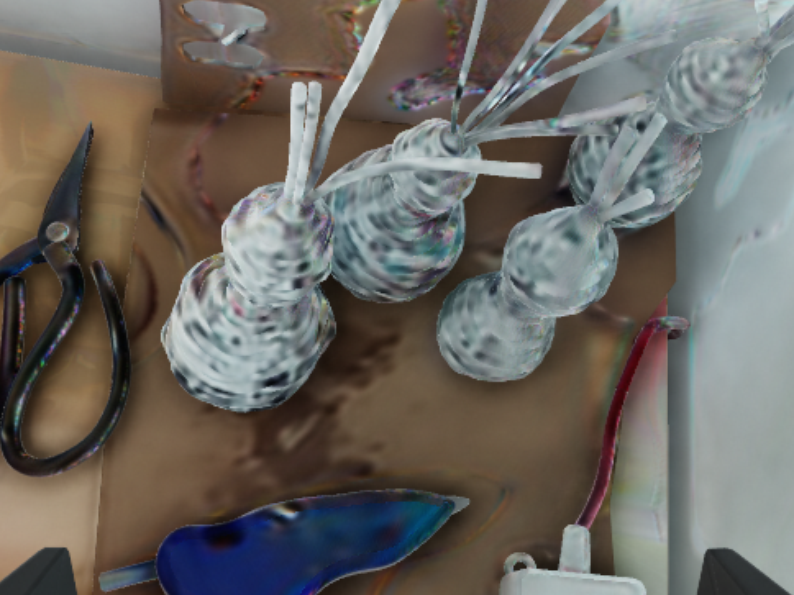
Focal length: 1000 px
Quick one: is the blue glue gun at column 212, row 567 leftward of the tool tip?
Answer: Yes
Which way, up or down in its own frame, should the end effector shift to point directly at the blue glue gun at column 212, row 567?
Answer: Move the gripper down.
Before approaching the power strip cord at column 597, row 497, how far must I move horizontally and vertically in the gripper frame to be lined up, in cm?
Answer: Move 8.7 centimetres right and 18.1 centimetres down.
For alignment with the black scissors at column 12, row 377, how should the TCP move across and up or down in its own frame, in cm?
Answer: You'd move 14.9 centimetres left and 13.7 centimetres down.
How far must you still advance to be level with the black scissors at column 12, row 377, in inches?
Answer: Still 9.6 inches.
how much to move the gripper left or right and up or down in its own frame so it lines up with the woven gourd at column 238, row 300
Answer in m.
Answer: You'd move 0.053 metres left and 0.092 metres down.
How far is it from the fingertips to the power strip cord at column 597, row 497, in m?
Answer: I'd put it at 0.301 metres.
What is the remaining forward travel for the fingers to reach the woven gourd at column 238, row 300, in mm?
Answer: 228 millimetres ahead.
